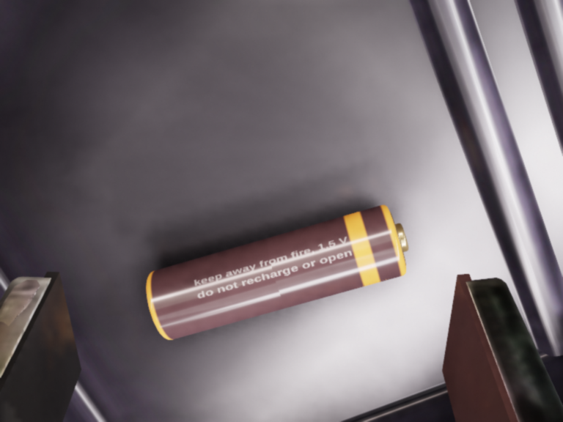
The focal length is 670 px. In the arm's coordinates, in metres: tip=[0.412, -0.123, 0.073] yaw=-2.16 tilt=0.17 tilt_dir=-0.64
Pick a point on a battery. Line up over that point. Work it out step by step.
Battery: at (333, 247)
Spot straight below the gripper: (260, 272)
Gap right in the picture ≈ 0.014 m
Gap up in the picture ≈ 0.004 m
Picture right, in the arm's axes = (cos(yaw), sin(yaw)) = (cos(-2.16), sin(-2.16)) = (-0.556, -0.831)
Picture up, in the arm's axes = (-sin(yaw), cos(yaw)) = (0.831, -0.556)
Move = gap right * picture right + gap up * picture up = 0.014 * (-0.556, -0.831) + 0.004 * (0.831, -0.556) = (-0.004, -0.014) m
Target = tip + move = (0.412, -0.123) + (-0.004, -0.014) = (0.408, -0.137) m
Length of the move = sqrt((-0.004)^2 + (-0.014)^2) = 0.015 m
Lined up already (within 0.02 m)? 0.015 < 0.02, so yes
